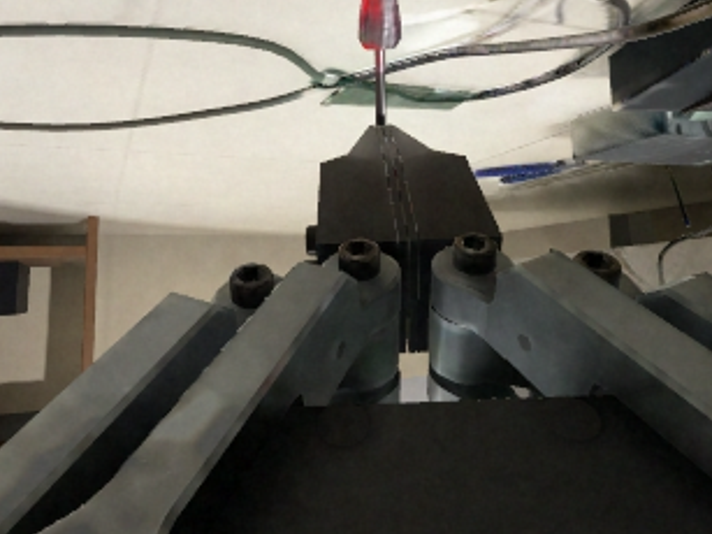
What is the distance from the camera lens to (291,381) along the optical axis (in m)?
0.052

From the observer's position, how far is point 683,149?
0.520 metres

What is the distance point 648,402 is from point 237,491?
3.4 centimetres

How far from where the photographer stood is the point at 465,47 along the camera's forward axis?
0.335 metres

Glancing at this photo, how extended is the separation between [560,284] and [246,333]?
0.098ft

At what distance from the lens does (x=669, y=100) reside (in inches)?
13.79

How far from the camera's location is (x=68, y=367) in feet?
4.527

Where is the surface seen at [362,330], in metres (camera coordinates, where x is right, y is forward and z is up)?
(0.000, 0.069, -0.007)

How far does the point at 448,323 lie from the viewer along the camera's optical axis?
0.245 ft

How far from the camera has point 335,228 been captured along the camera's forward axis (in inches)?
3.25

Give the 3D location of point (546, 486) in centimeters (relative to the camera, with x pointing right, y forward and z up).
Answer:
(1.4, 4.8, -1.6)

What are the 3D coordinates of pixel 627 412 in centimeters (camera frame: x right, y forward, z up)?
(2.3, 5.3, -1.2)

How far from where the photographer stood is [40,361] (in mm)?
1355

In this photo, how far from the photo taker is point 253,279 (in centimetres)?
6.9
